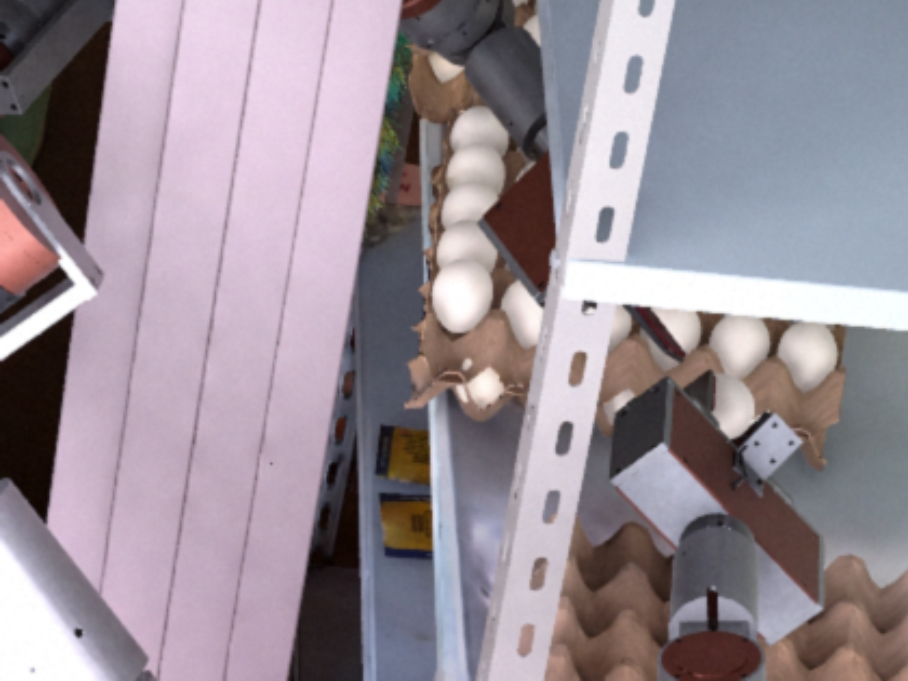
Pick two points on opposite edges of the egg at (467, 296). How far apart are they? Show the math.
True span ≈ 4.1 cm
Edge pixels: (432, 296), (492, 296)
Span in pixels = 492 - 432 = 60 px
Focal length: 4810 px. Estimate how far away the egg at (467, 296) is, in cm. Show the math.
Depth = focal length · true span / span in pixels = 4810 · 4.1 / 60 = 328.7 cm
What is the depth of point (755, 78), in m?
2.912
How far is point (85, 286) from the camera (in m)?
2.508
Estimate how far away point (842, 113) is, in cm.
289.7
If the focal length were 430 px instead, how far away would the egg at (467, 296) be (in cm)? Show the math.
Depth = focal length · true span / span in pixels = 430 · 4.1 / 60 = 29.4 cm
